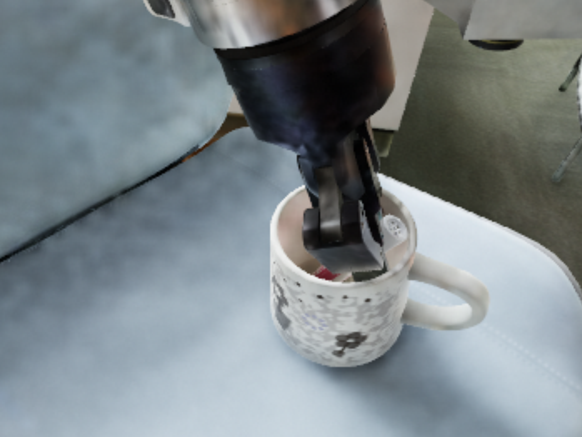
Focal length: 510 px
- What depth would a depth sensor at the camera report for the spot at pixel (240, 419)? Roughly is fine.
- Approximately 35 cm.
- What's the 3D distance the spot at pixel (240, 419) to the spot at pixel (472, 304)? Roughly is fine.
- Approximately 16 cm.
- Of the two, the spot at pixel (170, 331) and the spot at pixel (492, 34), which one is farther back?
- The spot at pixel (170, 331).
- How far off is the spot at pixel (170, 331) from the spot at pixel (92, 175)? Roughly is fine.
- Approximately 18 cm.
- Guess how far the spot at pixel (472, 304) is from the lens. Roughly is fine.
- Approximately 32 cm.
